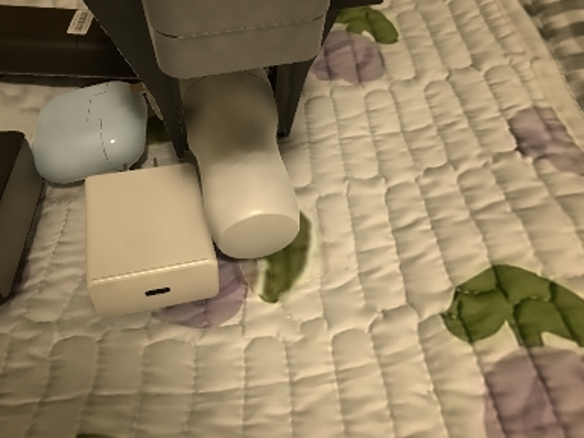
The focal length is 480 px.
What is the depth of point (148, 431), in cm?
14.0
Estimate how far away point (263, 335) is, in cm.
17.0
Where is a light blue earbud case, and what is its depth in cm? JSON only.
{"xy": [70, 140], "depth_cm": 20.2}
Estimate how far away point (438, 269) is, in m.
0.173
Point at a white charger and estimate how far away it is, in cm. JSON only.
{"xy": [151, 238], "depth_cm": 17.0}
